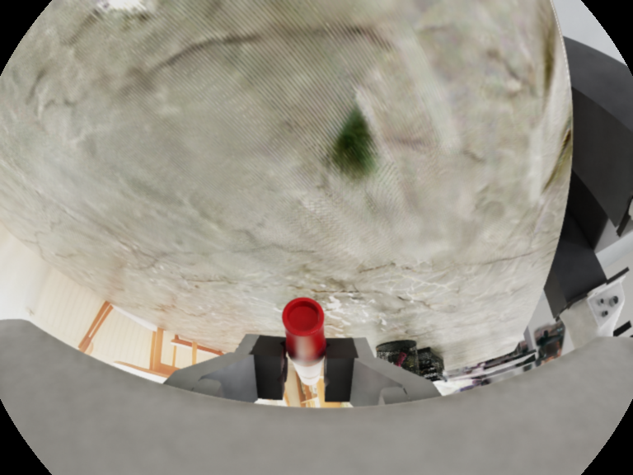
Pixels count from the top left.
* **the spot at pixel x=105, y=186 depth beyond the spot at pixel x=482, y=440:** 4.7 in
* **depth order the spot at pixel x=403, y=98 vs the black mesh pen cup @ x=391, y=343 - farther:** The black mesh pen cup @ x=391, y=343
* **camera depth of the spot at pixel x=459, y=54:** 2.9 in
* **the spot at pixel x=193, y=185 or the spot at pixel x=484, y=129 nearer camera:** The spot at pixel x=484, y=129
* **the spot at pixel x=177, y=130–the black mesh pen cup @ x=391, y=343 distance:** 17.2 in
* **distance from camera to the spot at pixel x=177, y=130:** 4.4 in
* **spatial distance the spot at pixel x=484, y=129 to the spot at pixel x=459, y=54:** 1.8 in
